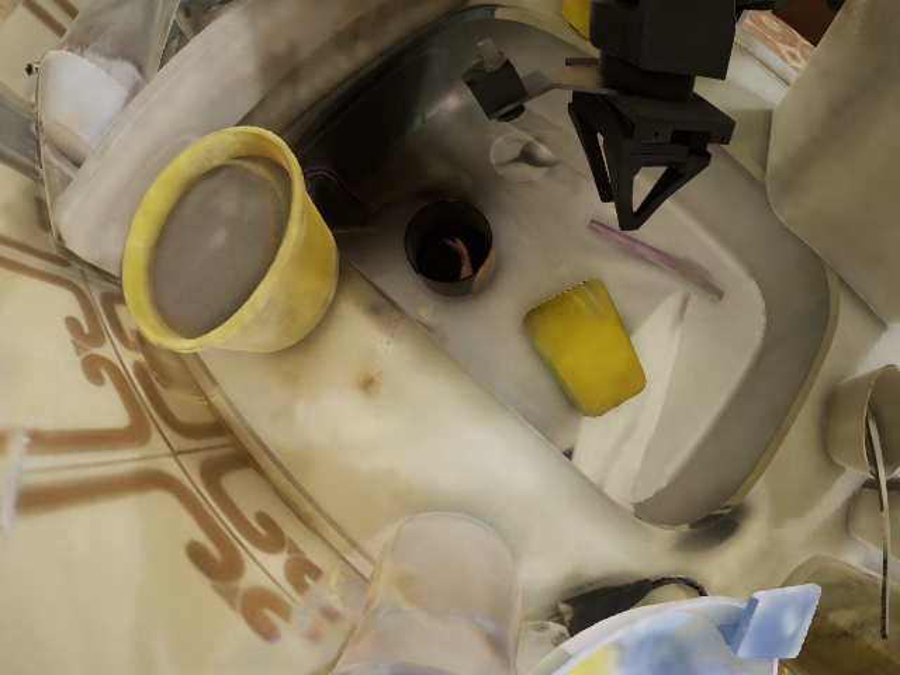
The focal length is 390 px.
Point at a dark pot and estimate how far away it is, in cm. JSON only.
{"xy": [439, 238], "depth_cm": 36.2}
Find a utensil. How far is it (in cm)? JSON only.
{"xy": [873, 438], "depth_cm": 14.2}
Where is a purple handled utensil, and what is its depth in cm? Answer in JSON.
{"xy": [665, 259], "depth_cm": 33.0}
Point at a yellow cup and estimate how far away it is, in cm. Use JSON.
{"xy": [231, 207], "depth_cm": 17.3}
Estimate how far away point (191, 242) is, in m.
0.173
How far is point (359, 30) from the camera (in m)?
0.222
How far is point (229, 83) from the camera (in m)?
0.186
